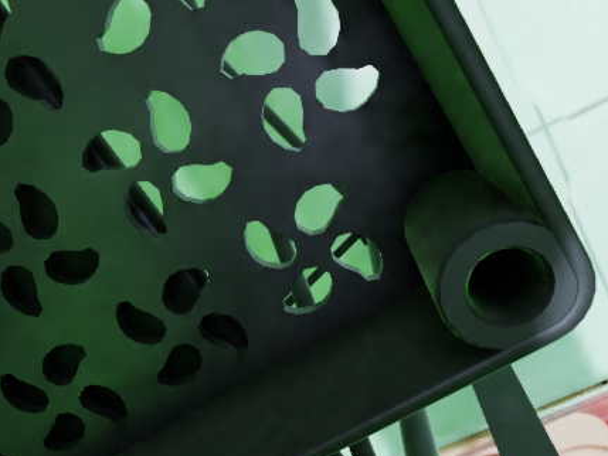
Q1. which is deeper pixel x=104, y=366 or the black tray seen at x=469, y=204
Options: the black tray seen at x=469, y=204 | pixel x=104, y=366
A1. pixel x=104, y=366

Q2. which is deeper pixel x=425, y=412 or pixel x=386, y=20
Options: pixel x=386, y=20 | pixel x=425, y=412
A2. pixel x=425, y=412

Q3. which is deeper pixel x=109, y=392 or pixel x=305, y=57
Options: pixel x=109, y=392 | pixel x=305, y=57
A3. pixel x=109, y=392

Q4. depth of pixel x=19, y=98
Options: 44 mm | 23 mm | 12 mm | 83 mm
A4. 83 mm

